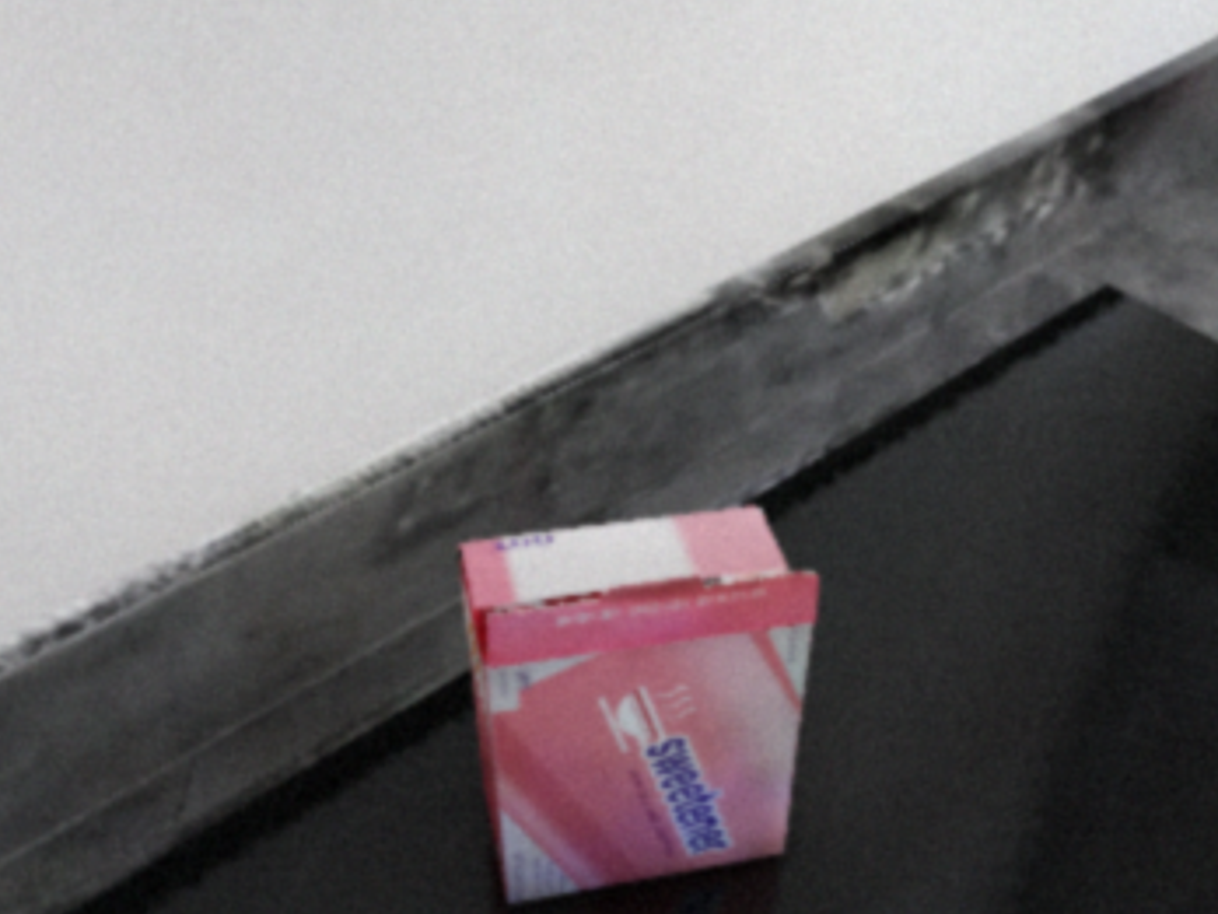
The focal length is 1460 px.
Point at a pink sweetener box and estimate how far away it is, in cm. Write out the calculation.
Location: (652, 733)
Endpoints: (476, 723), (804, 683)
Span in pixels = √((804 − 476)² + (723 − 683)²) = 330 px
Real span ≈ 12.6 cm
Distance = focal length × real span ÷ span in pixels = 1460 × 12.6 ÷ 330 = 55.7 cm
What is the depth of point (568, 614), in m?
0.508
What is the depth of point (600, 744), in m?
0.563
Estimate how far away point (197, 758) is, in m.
0.679
